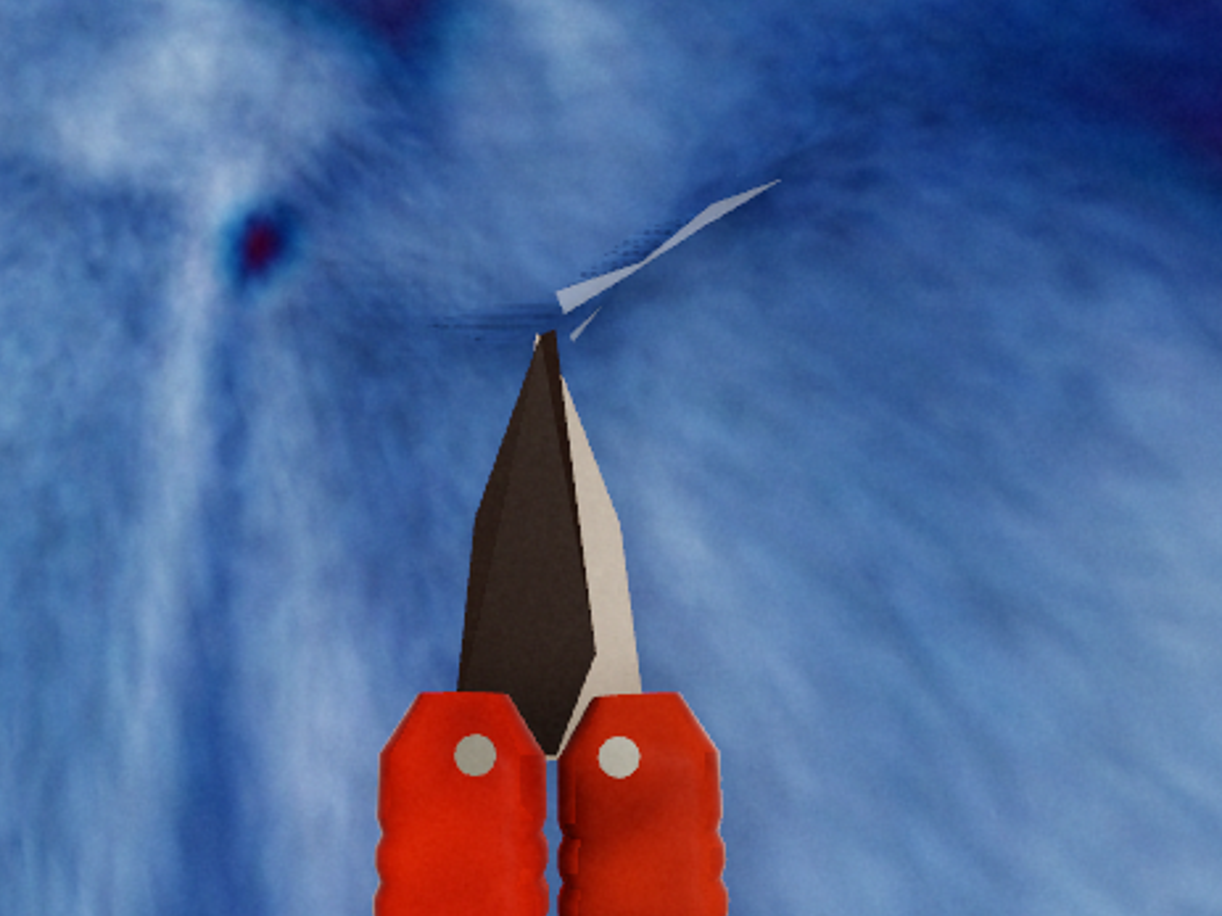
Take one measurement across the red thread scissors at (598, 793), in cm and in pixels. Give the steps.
True size ≈ 2.2 cm
Edges: (377, 793), (722, 793)
Size in the image = 722 - 377 = 345 px
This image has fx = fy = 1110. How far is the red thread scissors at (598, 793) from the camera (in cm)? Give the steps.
Depth = focal length · true size / size in the image = 1110 · 2.2 / 345 = 7.1 cm
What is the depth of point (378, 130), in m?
0.103
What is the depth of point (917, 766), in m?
0.073
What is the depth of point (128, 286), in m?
0.120
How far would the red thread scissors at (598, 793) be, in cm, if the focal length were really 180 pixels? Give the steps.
Depth = focal length · true size / size in the image = 180 · 2.2 / 345 = 1.1 cm
